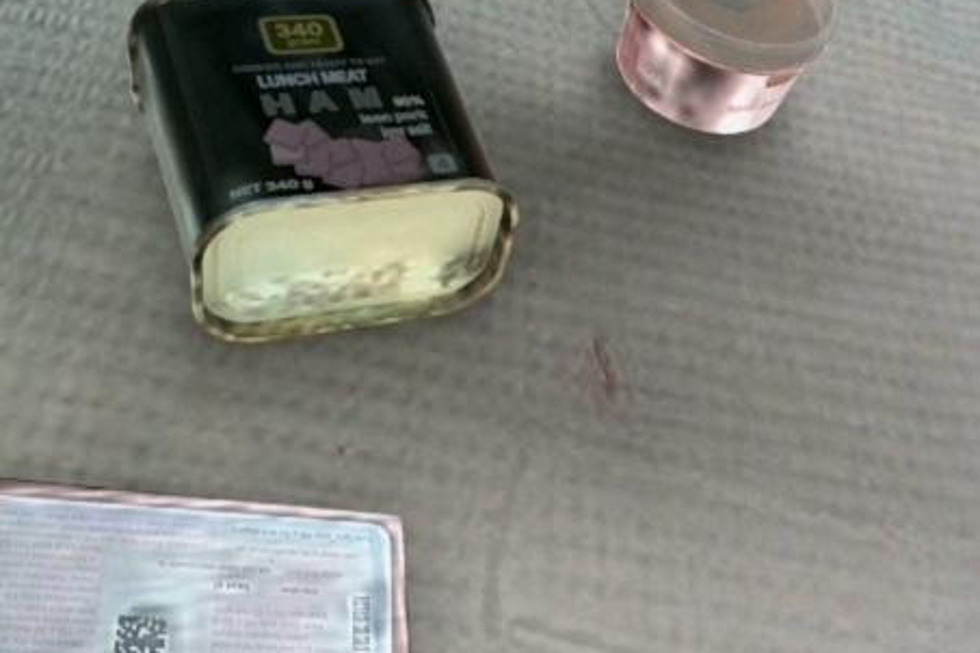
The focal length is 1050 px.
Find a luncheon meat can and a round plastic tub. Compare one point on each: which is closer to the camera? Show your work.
Luncheon meat can: at (284, 174), depth: about 28.2 cm
Round plastic tub: at (658, 63), depth: about 40.0 cm
Compare the depths: 28.2 < 40.0
Answer: luncheon meat can
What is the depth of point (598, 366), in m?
0.347
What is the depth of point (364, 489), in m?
0.304
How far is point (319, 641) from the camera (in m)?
0.254
